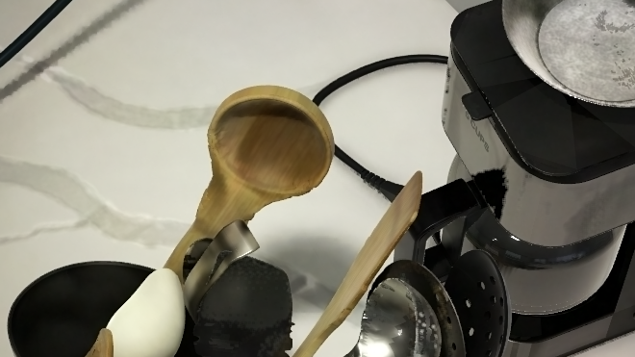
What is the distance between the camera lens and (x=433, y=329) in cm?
90.3

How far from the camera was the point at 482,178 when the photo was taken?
3.549ft

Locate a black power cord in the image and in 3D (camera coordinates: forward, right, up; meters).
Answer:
(363, 70), at (1.354, 0.036, 0.085)

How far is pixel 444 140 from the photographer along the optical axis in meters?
1.327

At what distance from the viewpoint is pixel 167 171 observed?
4.285 feet

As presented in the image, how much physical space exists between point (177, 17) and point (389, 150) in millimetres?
211

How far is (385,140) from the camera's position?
132.6 centimetres

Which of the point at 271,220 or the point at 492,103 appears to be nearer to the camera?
the point at 492,103

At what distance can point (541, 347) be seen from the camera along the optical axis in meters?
1.189

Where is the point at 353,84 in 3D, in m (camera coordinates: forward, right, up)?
(1.356, 0.028, 0.074)

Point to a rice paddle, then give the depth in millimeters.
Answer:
(155, 304), 1006 millimeters

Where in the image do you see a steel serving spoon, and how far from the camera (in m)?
(407, 323), 0.946 m

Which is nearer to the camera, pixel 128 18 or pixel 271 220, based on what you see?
pixel 271 220

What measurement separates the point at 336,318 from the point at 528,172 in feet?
0.476

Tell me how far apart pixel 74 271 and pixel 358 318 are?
0.235 m

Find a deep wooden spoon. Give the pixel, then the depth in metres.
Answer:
[296, 151], 0.993 metres

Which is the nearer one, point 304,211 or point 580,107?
point 580,107

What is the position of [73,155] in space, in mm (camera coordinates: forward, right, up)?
(1313, -186, 18)

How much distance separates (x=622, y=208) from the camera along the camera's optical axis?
1063mm

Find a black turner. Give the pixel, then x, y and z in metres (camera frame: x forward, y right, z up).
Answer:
[239,342], at (1.034, -0.047, -0.098)

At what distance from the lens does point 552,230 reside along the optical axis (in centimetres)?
105.6

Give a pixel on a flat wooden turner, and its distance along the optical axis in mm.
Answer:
(365,264), 982 mm

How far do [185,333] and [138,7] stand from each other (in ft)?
1.216
